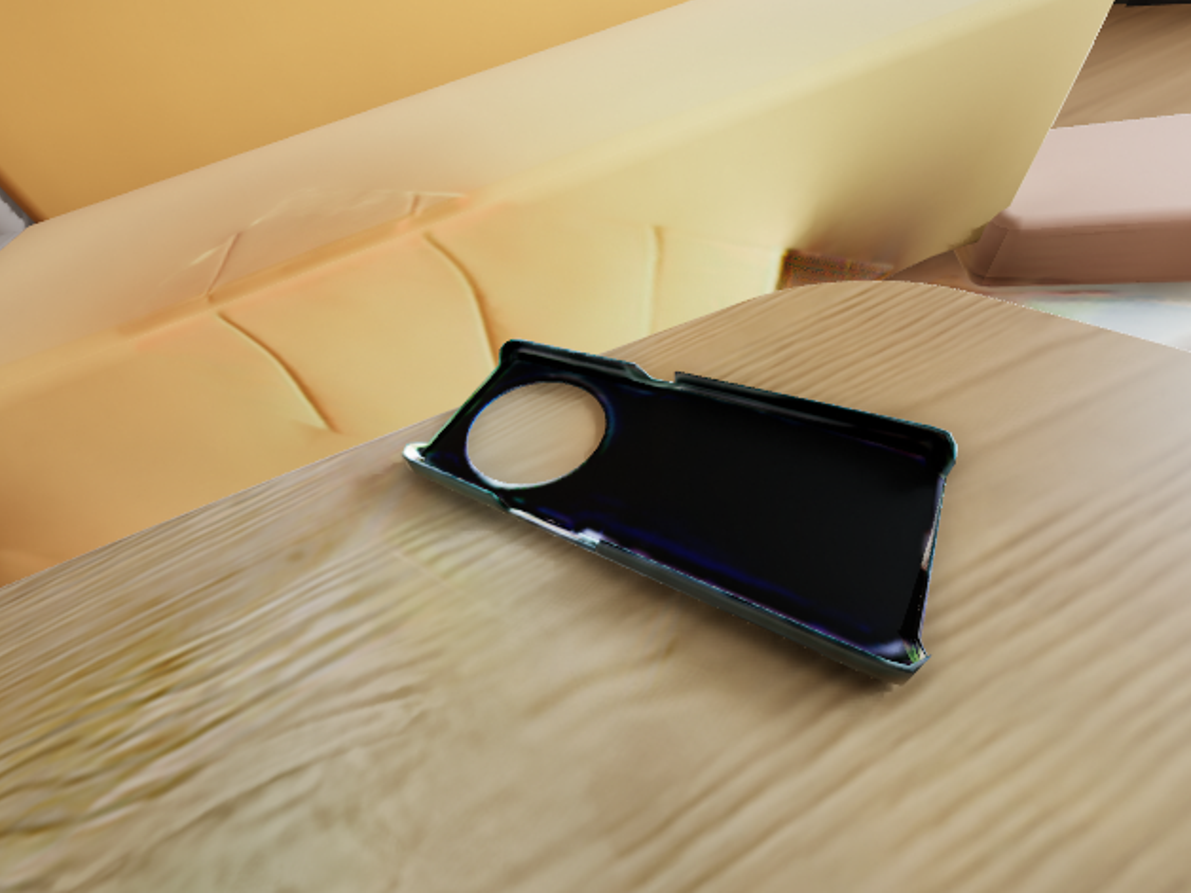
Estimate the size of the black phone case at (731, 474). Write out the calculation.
Real size ≈ 16.5 cm
Edges: (495, 369), (932, 564)
Apparent size = √((932 − 495)² + (564 − 369)²) = 479 px
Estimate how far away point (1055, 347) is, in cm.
16.5
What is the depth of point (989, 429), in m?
0.15
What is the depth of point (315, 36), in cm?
78.9
